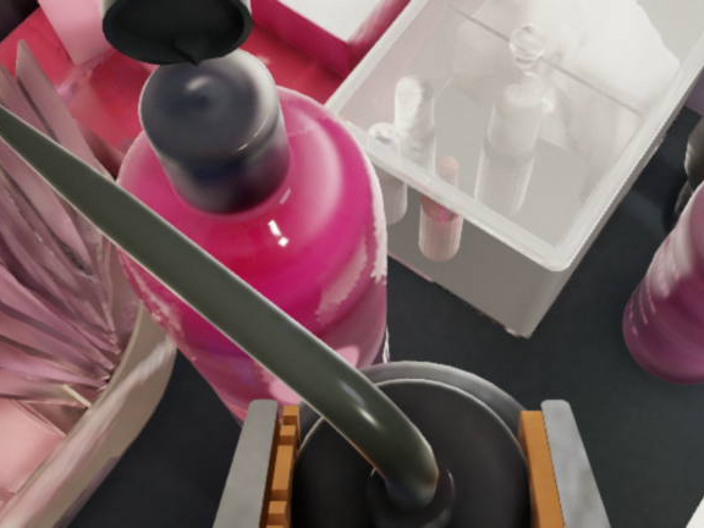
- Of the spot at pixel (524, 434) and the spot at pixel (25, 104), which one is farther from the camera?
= spot at pixel (25, 104)
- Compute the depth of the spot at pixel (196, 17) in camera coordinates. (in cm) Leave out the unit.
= 18.1
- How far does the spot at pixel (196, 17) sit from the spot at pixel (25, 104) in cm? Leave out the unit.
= 17.0
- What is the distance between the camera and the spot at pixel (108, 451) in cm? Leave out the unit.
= 38.5
